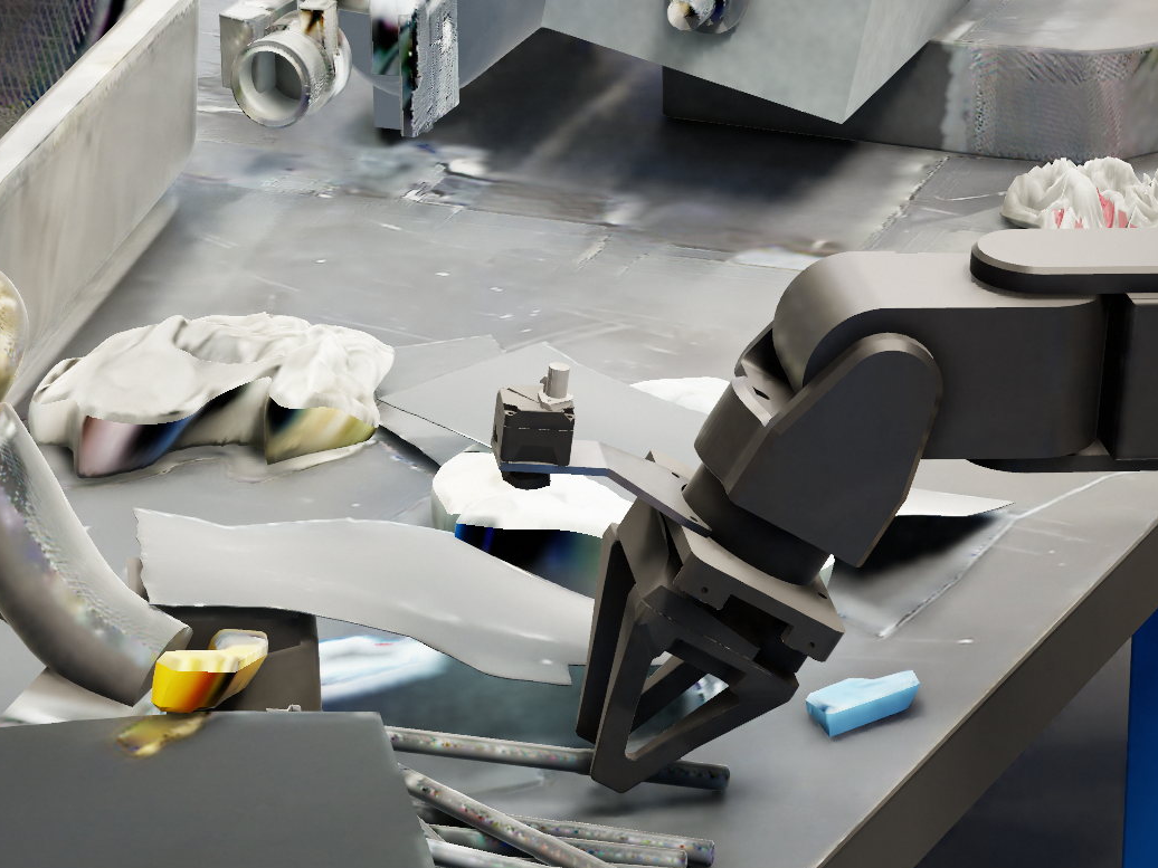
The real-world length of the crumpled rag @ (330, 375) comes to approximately 0.15 metres.
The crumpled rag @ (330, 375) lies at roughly 1.99 metres from the camera.
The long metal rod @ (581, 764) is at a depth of 1.68 metres.
